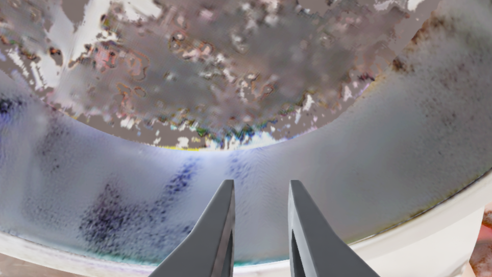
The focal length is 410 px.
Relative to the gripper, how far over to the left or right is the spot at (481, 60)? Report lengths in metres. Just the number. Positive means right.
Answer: 0.080
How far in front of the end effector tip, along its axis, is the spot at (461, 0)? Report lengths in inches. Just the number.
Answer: 2.4
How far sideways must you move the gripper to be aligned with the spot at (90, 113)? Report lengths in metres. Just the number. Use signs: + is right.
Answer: -0.081
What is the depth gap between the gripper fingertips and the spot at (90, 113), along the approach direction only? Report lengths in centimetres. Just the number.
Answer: 7.0
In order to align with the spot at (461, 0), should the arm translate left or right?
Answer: right
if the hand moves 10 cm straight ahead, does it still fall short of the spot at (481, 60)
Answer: No.
